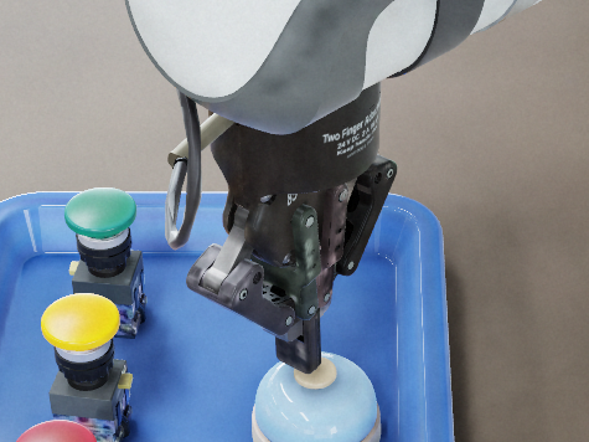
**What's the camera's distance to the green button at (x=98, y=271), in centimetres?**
approx. 88 centimeters

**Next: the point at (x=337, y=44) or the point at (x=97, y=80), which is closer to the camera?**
the point at (x=337, y=44)

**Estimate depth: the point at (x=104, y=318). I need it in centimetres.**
approx. 79 centimeters

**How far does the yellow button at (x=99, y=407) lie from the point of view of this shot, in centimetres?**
approx. 81 centimeters

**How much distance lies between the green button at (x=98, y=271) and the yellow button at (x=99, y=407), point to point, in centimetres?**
approx. 9 centimeters

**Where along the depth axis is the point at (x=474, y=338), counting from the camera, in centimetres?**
approx. 89 centimeters

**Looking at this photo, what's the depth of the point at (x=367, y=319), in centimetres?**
approx. 90 centimeters

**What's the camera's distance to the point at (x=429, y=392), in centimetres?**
approx. 82 centimeters

